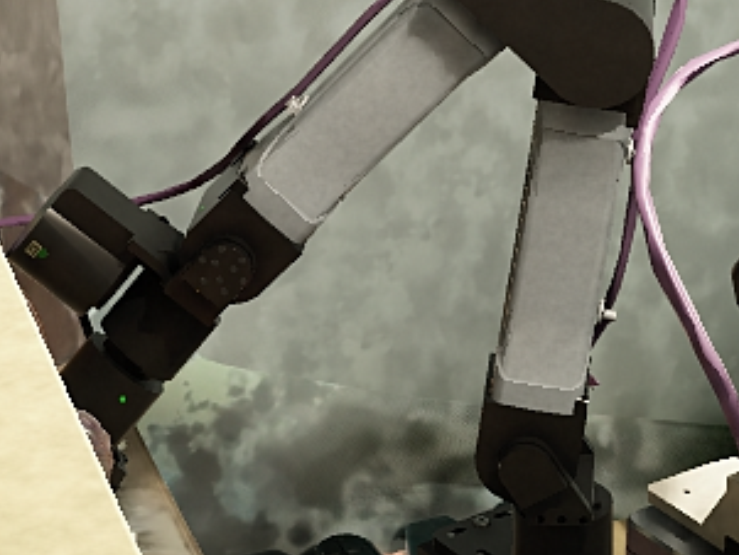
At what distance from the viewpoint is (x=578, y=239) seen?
1.41m

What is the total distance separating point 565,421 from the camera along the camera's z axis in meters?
1.45

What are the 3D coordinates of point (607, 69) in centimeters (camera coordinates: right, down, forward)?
(13.1, -11.4, 134.5)

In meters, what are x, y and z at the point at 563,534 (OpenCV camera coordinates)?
(0.118, 0.156, 1.486)

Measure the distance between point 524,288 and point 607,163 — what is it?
9.3 centimetres

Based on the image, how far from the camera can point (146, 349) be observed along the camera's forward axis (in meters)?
1.46

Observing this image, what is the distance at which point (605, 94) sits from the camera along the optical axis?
1351 millimetres

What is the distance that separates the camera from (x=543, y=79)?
1.35m

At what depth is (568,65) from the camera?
134.6 cm

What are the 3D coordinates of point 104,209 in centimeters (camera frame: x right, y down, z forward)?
(-15.7, -4.0, 144.4)

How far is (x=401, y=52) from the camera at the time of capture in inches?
54.20

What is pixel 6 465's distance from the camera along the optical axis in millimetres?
667

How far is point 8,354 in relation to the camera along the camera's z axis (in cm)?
73.0
